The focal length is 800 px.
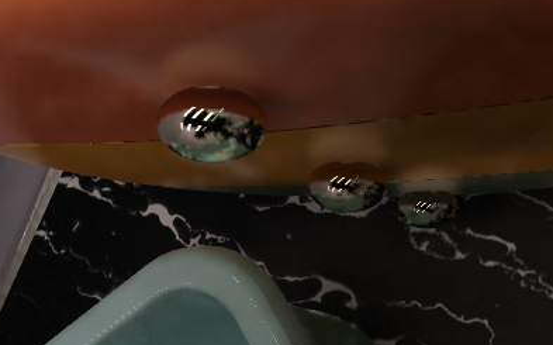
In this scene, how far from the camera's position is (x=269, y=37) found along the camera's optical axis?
13.5 cm

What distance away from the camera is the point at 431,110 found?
0.172 meters

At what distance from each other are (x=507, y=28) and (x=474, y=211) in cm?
22.7

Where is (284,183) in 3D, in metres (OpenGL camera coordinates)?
(0.003, -0.004, -0.273)

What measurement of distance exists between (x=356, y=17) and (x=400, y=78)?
2.7cm

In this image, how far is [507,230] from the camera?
13.47 inches

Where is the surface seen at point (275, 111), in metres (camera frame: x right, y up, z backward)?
(0.000, 0.013, -0.174)

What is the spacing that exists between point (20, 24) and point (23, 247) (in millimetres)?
398

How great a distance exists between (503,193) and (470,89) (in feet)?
0.649

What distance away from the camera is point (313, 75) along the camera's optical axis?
0.496 feet

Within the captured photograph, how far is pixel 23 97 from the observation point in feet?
0.573

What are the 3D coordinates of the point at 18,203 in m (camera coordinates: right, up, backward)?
(-0.159, -0.019, -0.491)

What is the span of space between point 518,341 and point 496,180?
0.100m

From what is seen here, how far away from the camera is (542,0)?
12.4 centimetres

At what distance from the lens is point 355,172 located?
220mm

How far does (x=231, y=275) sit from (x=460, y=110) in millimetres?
89

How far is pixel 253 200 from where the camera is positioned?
1.309 feet

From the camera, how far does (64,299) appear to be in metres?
0.444
